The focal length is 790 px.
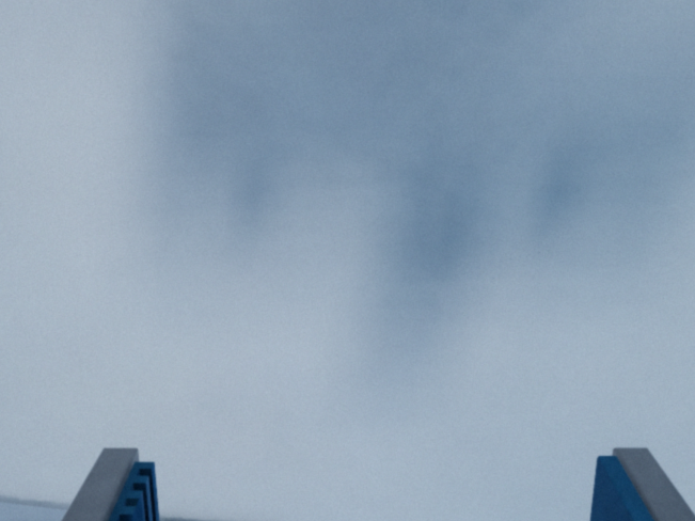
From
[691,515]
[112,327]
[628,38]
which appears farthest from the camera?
[112,327]

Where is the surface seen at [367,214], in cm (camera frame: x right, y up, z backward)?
(0.6, 1.4, -23.7)

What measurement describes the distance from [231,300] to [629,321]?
0.411ft

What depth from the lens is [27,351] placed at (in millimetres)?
249

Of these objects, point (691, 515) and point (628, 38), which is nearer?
point (691, 515)

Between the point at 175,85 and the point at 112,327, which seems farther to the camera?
the point at 112,327

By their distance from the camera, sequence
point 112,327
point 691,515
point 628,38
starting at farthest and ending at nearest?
point 112,327
point 628,38
point 691,515

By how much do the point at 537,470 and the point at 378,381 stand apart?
0.063 m

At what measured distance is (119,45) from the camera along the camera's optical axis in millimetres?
220

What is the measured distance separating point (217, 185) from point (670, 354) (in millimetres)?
153

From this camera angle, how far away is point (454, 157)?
0.762ft

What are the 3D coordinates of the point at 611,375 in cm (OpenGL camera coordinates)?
(8.5, -3.7, -25.6)

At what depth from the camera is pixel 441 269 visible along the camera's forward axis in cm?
24.3

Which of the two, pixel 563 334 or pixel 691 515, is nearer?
pixel 691 515

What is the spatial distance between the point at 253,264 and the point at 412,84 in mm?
72

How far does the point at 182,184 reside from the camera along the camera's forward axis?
0.233 meters

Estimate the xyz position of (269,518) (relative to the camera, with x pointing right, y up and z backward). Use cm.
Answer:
(-2.6, -8.8, -27.0)

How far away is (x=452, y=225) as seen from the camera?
239 mm

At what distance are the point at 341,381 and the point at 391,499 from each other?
0.047 meters

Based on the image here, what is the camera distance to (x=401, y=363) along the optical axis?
0.253 meters

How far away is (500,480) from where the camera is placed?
26.7 cm

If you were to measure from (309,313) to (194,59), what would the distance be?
8.3 cm

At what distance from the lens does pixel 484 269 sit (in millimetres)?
244
